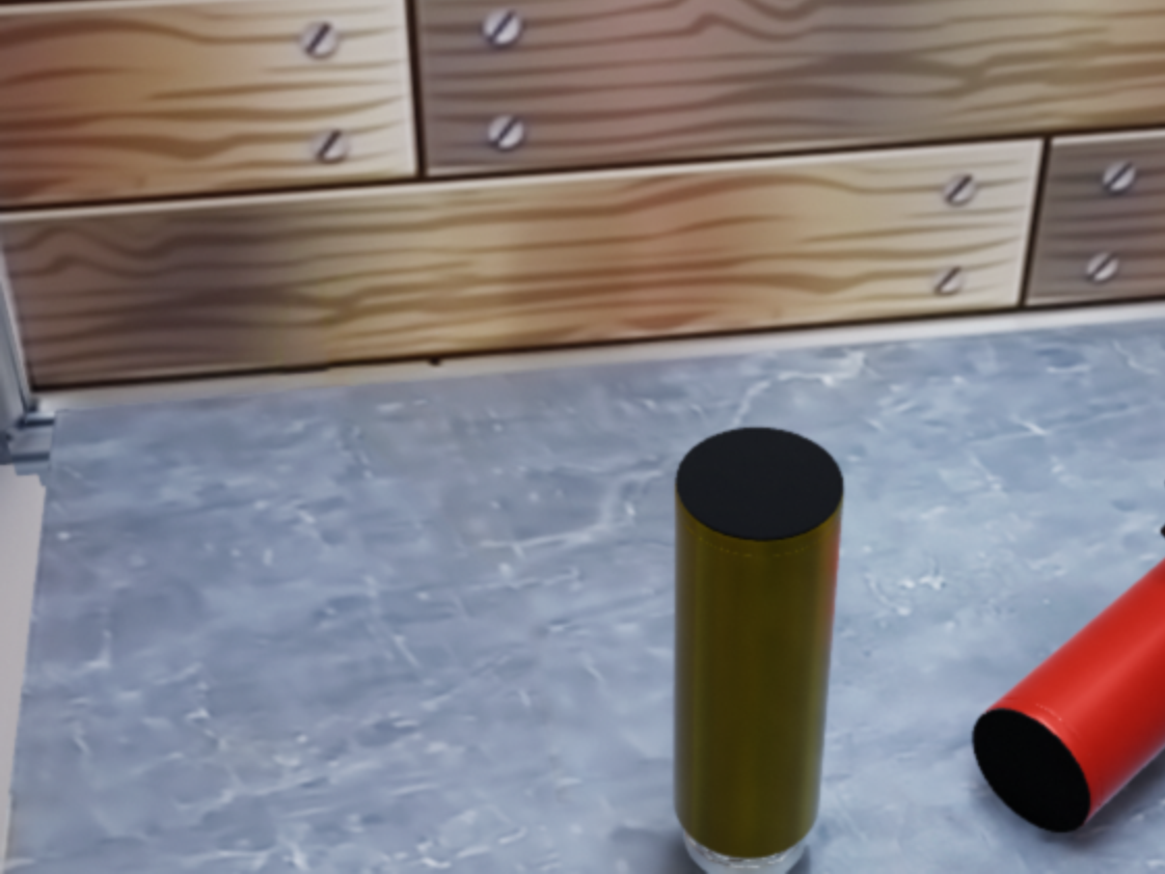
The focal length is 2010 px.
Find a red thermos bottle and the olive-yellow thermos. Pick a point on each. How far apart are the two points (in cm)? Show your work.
Red thermos bottle: pixel (1132, 650), depth ≈ 92.5 cm
Olive-yellow thermos: pixel (752, 621), depth ≈ 78.3 cm
Difference across the image ≈ 18.4 cm
Depth difference = 92.5 - 78.3 = 14.2 cm
Distance = √(difference across the image² + depth difference²) = √(18.4² + 14.2²) = 23.2 cm
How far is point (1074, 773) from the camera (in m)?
0.89
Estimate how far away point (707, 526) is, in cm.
76.2
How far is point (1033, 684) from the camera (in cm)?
91.6
